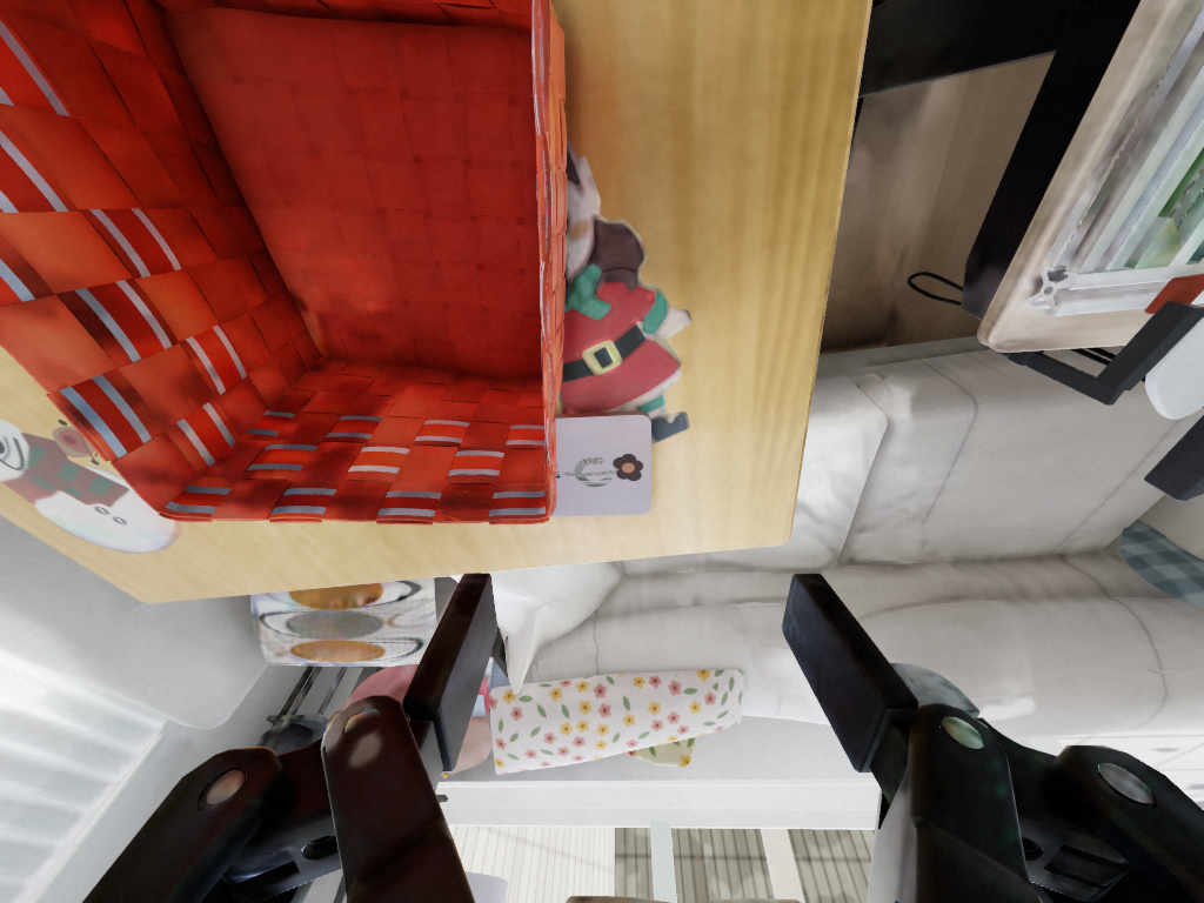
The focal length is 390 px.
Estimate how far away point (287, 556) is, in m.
0.276
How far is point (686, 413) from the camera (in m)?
0.194
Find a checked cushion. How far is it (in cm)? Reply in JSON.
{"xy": [1156, 553], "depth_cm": 101.1}
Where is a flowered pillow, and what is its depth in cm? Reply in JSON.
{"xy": [694, 701], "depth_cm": 106.9}
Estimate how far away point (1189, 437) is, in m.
0.484
